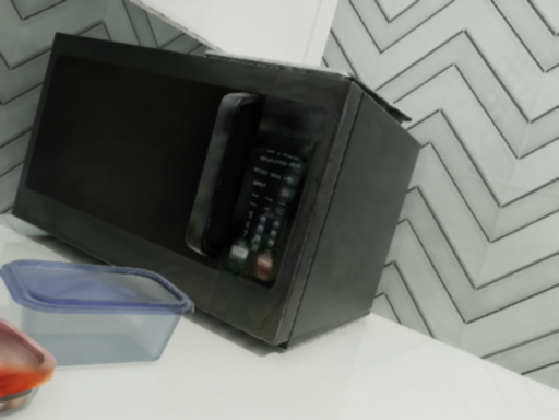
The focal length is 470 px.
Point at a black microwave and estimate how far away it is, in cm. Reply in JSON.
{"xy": [205, 170], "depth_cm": 54.8}
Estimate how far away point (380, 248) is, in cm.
79.5
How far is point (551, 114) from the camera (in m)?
0.778
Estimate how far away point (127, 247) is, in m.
0.653
